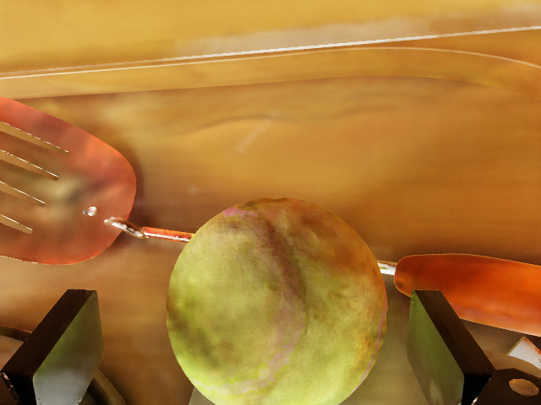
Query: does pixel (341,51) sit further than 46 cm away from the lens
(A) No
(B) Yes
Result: A
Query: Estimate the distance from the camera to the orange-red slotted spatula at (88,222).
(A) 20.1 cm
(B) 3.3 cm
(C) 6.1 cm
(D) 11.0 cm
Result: A
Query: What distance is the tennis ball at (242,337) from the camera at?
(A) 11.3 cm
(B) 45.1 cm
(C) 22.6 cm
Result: A
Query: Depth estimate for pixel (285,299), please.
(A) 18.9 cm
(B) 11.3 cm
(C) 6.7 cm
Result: B
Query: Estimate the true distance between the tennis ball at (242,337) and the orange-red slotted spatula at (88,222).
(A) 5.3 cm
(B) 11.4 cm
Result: B
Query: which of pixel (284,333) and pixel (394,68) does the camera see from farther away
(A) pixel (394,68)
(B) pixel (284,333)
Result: A
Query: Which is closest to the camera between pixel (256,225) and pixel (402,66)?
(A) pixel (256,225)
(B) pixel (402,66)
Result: A
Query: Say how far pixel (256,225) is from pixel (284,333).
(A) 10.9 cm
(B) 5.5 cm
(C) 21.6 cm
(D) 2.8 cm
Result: D
